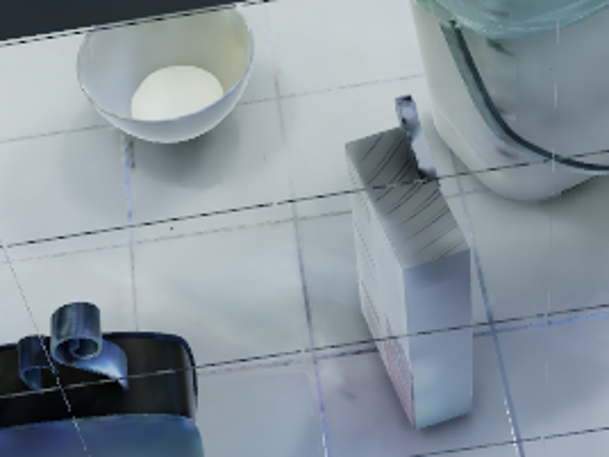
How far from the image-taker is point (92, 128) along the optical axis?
3.705 ft

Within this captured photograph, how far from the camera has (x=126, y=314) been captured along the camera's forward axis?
3.365 ft

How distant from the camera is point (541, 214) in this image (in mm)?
1043

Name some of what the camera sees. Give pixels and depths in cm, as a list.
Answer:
- box [389, 244]: 83.6 cm

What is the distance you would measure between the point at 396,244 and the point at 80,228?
31.4cm

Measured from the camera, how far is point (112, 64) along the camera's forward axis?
1.121 meters

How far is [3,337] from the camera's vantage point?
1024 mm

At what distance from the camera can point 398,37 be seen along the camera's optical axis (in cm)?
115.3

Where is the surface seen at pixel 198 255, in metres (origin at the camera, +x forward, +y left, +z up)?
(1.049, 0.070, -0.018)

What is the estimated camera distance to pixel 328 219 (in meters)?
1.058

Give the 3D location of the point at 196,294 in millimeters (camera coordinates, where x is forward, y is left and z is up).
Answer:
(1030, 71, -43)

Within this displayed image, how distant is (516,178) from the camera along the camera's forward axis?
3.367 feet
